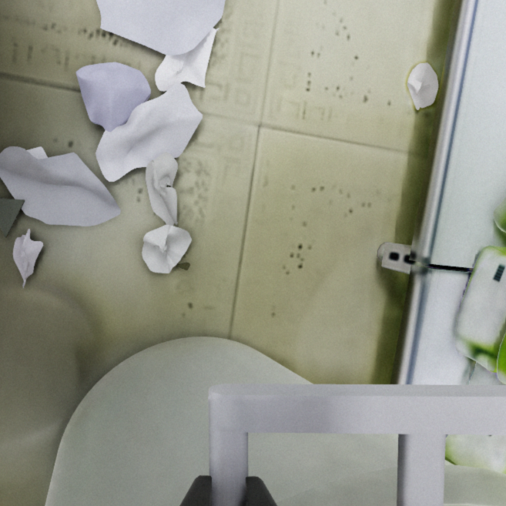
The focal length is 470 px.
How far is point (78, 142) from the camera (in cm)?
47.0
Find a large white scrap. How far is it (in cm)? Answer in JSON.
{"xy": [151, 11], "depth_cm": 46.4}
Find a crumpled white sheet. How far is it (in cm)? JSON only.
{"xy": [126, 144], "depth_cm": 46.4}
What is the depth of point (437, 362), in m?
0.473
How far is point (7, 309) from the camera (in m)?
0.468
